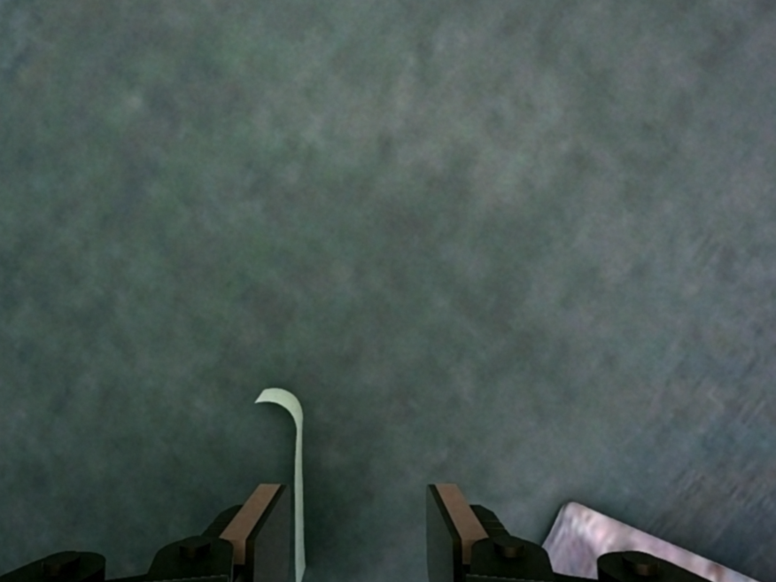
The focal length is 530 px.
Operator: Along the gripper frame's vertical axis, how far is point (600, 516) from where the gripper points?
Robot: down 18 millimeters
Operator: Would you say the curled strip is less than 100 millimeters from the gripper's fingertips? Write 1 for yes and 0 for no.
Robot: 1
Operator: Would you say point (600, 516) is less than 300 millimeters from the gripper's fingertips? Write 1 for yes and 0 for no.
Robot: 1
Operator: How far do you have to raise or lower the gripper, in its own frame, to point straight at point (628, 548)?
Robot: down 23 millimeters
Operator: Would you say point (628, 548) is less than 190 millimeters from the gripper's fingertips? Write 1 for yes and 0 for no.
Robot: 1
